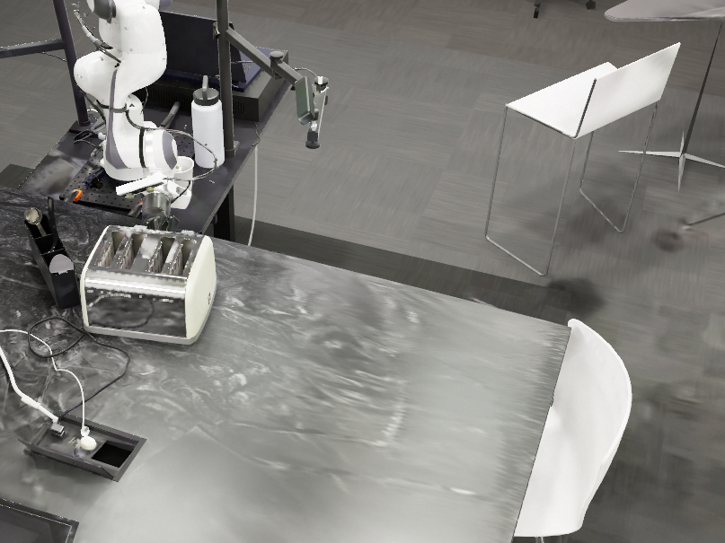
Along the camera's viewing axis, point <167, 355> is 2.4 m out.
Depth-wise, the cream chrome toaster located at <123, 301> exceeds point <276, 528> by 0.3 m.
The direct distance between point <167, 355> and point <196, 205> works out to 0.7 m.
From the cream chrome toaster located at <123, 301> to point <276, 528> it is 0.7 m.
